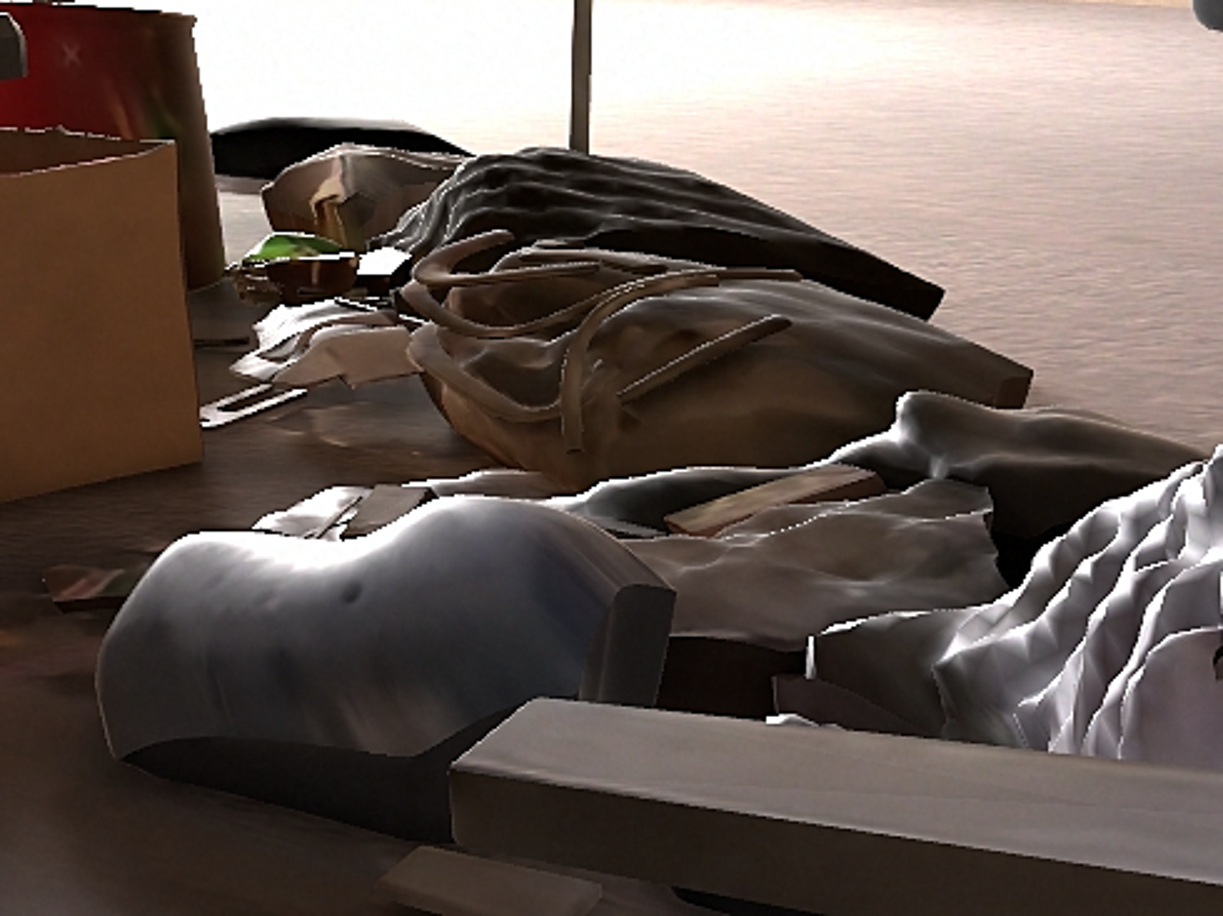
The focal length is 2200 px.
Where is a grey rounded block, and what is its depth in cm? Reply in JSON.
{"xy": [380, 630], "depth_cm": 60.1}
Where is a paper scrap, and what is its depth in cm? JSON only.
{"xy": [353, 368], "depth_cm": 100.0}
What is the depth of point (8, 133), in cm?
102.7
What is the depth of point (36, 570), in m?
0.821
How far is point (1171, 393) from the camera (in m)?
1.122
